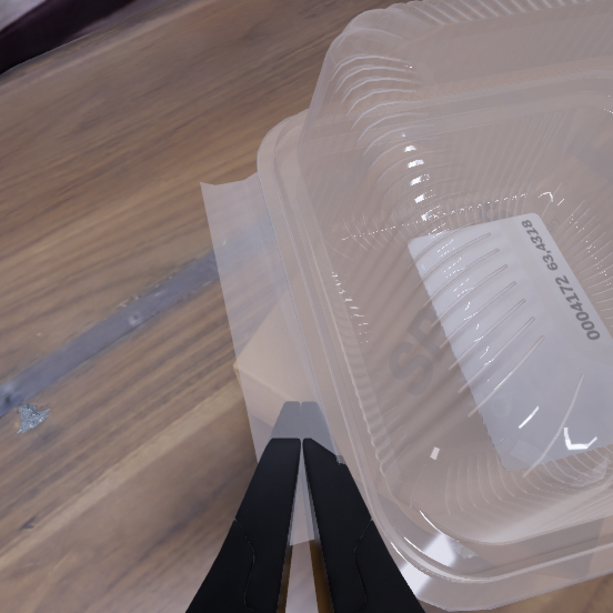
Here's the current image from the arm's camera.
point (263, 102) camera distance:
38.0 cm.
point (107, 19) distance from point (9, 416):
36.6 cm.
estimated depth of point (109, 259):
30.9 cm.
